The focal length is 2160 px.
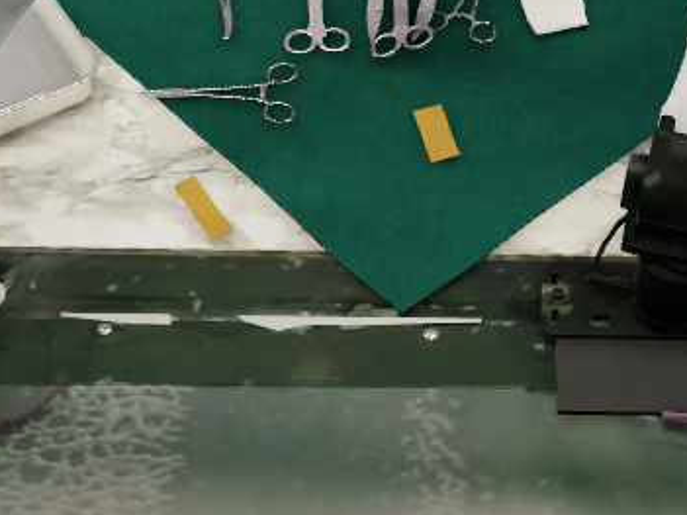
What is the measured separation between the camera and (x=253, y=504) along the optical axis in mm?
1516

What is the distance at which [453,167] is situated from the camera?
5.593 feet

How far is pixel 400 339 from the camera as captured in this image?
5.245 feet

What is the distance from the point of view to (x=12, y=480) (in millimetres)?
1538

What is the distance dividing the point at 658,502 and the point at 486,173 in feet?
1.075

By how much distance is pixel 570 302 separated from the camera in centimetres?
160.2

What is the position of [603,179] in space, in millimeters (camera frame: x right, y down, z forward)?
(205, -61, 1693)

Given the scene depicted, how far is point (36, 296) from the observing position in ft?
5.398

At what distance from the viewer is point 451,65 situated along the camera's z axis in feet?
5.827

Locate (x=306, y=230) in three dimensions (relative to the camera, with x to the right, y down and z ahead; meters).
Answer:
(-0.028, -0.021, 1.670)

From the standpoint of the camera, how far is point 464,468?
1.525 meters

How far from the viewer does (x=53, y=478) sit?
1.537 metres

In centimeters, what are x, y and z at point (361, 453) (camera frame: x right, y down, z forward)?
(1.3, 13.8, 153.8)
